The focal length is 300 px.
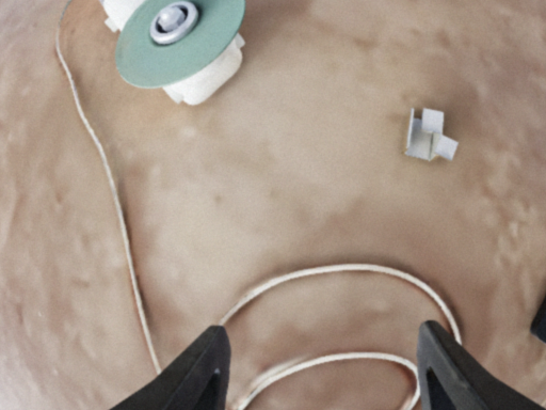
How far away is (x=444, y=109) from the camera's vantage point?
0.209m

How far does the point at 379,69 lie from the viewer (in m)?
0.223

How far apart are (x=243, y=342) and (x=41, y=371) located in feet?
0.932

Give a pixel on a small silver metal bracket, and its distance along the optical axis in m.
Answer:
(426, 141), 0.206 m

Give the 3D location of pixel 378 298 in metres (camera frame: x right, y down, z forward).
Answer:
(0.074, 0.068, 0.203)

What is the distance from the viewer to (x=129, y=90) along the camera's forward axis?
0.267 m

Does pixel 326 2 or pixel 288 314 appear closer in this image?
pixel 288 314

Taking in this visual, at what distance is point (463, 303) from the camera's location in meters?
0.189

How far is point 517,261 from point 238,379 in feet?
0.802

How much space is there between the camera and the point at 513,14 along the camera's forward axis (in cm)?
20.3

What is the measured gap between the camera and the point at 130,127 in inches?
10.23

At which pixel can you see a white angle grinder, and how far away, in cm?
(195, 15), 15.5 cm

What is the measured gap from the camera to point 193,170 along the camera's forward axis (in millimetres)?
241

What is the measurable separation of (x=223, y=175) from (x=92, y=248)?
0.490 feet

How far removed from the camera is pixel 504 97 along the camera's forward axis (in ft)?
0.651

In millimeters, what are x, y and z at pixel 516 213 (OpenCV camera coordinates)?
(193, 7, 187)

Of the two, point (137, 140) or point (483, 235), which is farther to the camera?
point (137, 140)

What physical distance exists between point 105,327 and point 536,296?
0.384 m
